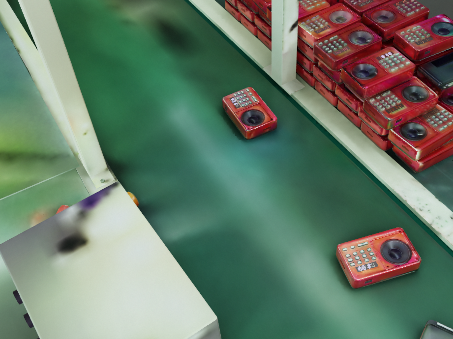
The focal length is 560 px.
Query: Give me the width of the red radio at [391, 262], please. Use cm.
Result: roughly 7.5 cm
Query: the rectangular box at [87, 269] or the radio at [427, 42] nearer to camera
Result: That's the rectangular box.
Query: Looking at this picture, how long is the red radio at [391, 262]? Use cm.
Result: Around 11.7 cm, longest side.
